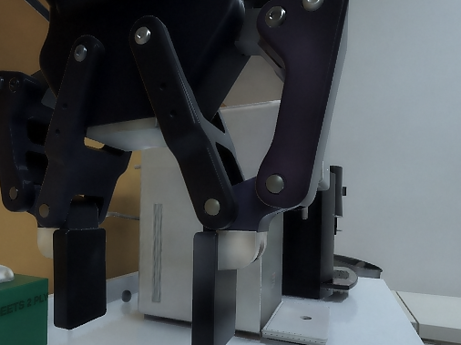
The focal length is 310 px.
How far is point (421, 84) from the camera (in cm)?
138.9
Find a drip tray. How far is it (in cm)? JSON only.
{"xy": [312, 334], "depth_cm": 47.5}
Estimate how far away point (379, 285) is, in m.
0.93
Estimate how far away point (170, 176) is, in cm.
56.3
